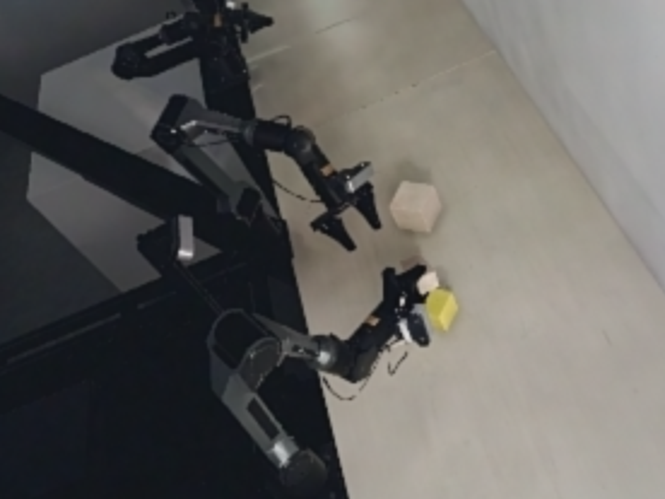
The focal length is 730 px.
The camera depth at the largest pale wooden cube at <408, 210> is 1.62 meters.
Relative to the camera, point <278, 374> sits at a depth of 1.60 meters.
In this image, the depth of point <191, 25> is roughly 2.11 meters.
In camera coordinates, point <237, 153> has a depth of 2.42 meters.
Between point <25, 391> and point <651, 418>, the one lying at greater depth is point <25, 391>.
Of point <280, 22> and point <54, 386>, the lower depth value goes to point <54, 386>.
distance from the largest pale wooden cube at <408, 210> to point <54, 386> is roughly 0.92 meters
